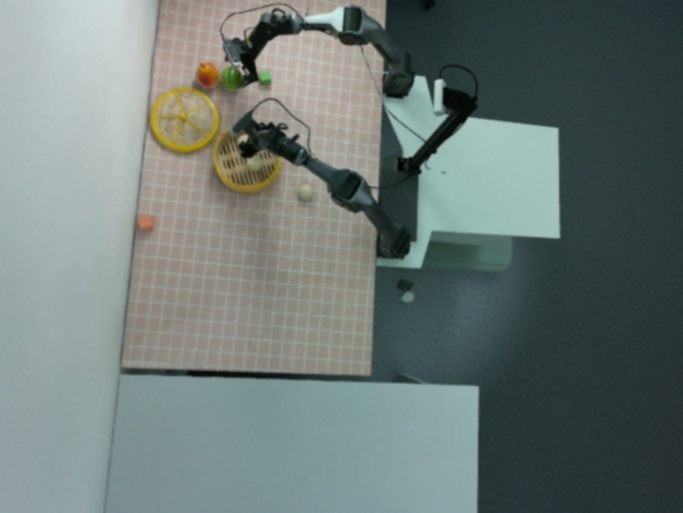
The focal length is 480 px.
Prompt: Guess how far the green toy watermelon at column 228, row 76 is from the lens. Reply in plain English.
Response: The green toy watermelon at column 228, row 76 is at a depth of 1.59 metres.

Prompt: Pick the nearer of the spot at pixel column 573, row 161 and the steamer basket at column 218, row 146. Reply in plain English.
Response: Of the spot at pixel column 573, row 161 and the steamer basket at column 218, row 146, the one in front from the camera's view is the steamer basket at column 218, row 146.

Prompt: How far away does the woven steamer lid at column 189, row 113 sit from the point where this was shot? Reply in plain English.
Response: The woven steamer lid at column 189, row 113 lies at roughly 1.59 metres from the camera.

Prompt: Depth reading at the spot at pixel column 542, row 39? Reply in plain English.
Response: The photo places the spot at pixel column 542, row 39 at a depth of 2.74 metres.

